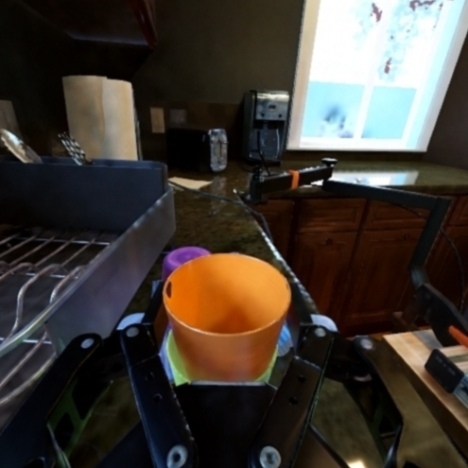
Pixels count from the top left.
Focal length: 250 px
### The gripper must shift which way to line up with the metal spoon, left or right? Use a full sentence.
In this image, the metal spoon sits on the gripper's left.

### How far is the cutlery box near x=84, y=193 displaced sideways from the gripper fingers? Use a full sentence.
Measured left/right from the fingertips, the cutlery box sits 21.8 cm to the left.

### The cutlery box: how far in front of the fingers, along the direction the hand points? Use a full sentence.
For the fingertips to be even with the cutlery box, the arm must advance 22.3 cm.

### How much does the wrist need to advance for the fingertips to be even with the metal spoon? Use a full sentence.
The axial distance from the jaws to the metal spoon is 24.1 cm.

